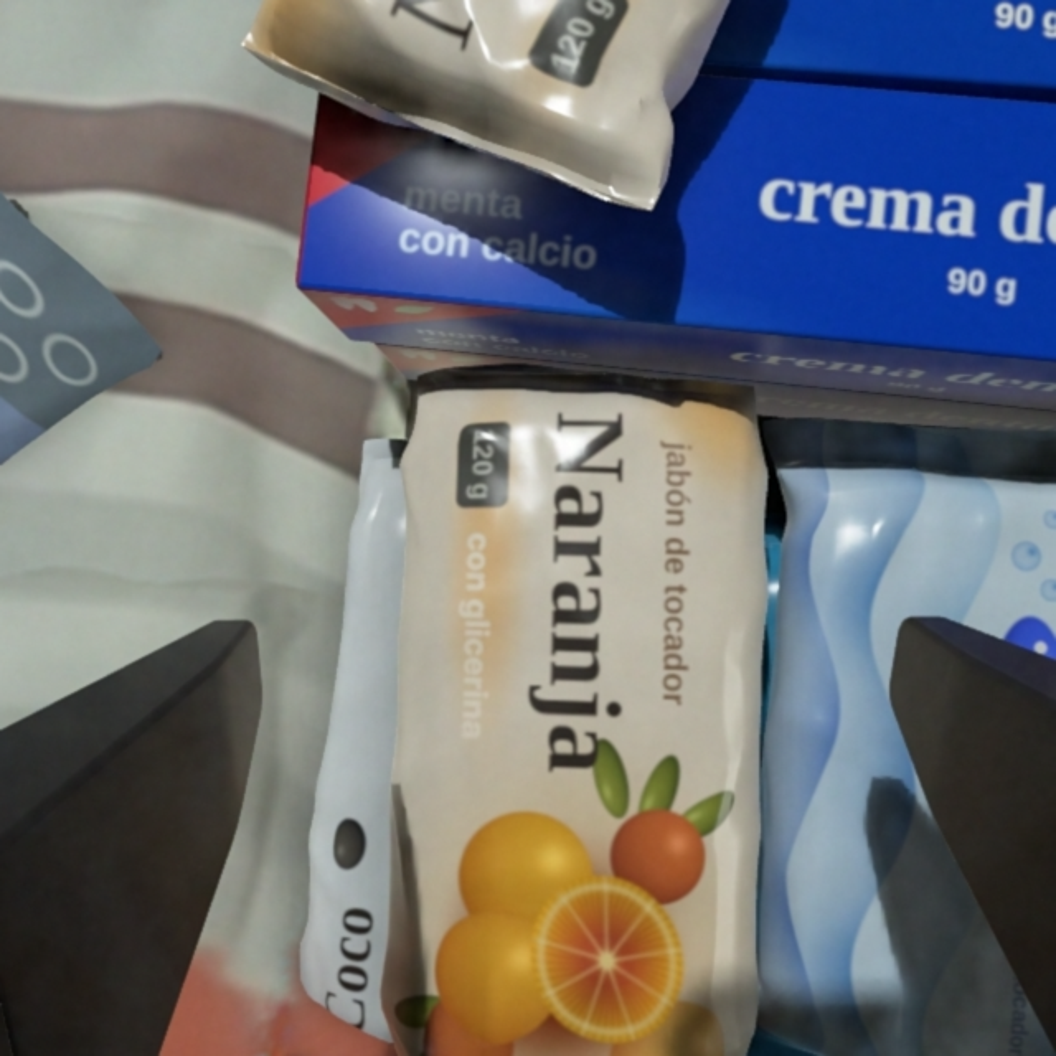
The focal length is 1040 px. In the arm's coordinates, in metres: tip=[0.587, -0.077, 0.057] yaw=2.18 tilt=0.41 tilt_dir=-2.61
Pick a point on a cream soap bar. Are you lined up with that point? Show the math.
Cream soap bar: pixel (548, 494)
Going straight down, the gripper lands at: (545, 638)
Error right in the image ≈ 0.000 m
Error up in the image ≈ 0.022 m
Image right, in the arm's axes = (cos(yaw), sin(yaw)) = (cos(2.18), sin(2.18)) = (-0.572, 0.820)
Image up, in the arm's axes = (-sin(yaw), cos(yaw)) = (-0.820, -0.572)
Move = error right × image right + error up × image up = 0.000 × (-0.572, 0.820) + 0.022 × (-0.820, -0.572) = (-0.018, -0.013) m
Goal = tip + move = (0.587, -0.077) + (-0.018, -0.013) = (0.569, -0.090) m
Distance to move = √((-0.018)² + (-0.013)²) = 0.022 m
Lined up (within 0.02 m)? 0.022 ≥ 0.02, so no
